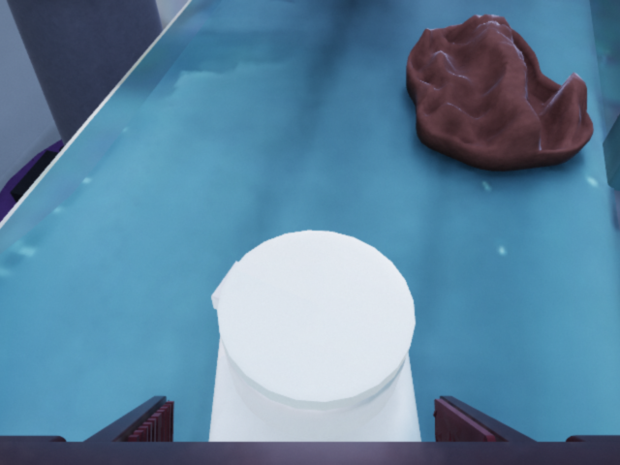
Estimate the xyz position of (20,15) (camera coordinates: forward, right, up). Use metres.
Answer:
(0.521, -0.297, 0.224)

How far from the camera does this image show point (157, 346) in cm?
22.6

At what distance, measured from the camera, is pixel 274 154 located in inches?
12.06

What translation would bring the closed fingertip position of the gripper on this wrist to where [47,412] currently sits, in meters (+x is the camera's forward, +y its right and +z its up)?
(0.045, -0.104, -0.011)

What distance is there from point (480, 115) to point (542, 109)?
5.3cm

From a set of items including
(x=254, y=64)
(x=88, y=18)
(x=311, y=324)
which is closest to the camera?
(x=311, y=324)

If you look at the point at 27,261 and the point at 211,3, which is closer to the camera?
the point at 27,261

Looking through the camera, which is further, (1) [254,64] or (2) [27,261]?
(1) [254,64]

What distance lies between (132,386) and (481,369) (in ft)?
0.48

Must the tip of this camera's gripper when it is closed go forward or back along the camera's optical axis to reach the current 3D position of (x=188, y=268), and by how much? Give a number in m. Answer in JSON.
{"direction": "forward", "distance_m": 0.092}

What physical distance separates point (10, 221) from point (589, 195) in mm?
312

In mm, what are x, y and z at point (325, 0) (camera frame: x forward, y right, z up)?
(425, 13, 190)

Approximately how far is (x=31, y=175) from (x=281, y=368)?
879mm

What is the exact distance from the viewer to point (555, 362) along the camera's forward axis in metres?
0.23

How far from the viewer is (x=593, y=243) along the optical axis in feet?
0.88

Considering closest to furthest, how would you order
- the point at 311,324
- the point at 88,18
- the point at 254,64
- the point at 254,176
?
1. the point at 311,324
2. the point at 254,176
3. the point at 254,64
4. the point at 88,18

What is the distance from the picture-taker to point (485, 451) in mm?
72

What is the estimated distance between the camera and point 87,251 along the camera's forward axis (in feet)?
0.85

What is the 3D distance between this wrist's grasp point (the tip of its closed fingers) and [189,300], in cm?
10.1

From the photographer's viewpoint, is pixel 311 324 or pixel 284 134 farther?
pixel 284 134

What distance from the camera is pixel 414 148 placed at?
1.021 ft

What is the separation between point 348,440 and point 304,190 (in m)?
0.18

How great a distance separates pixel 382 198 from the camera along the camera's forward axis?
28.5 centimetres

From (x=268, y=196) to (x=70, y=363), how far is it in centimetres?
12.9

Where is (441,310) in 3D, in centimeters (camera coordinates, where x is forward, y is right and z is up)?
(24.1, 6.0, -3.6)

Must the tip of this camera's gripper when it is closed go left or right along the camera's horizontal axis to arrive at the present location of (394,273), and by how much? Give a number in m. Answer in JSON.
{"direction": "right", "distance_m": 0.022}

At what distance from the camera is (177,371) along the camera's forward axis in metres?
0.22
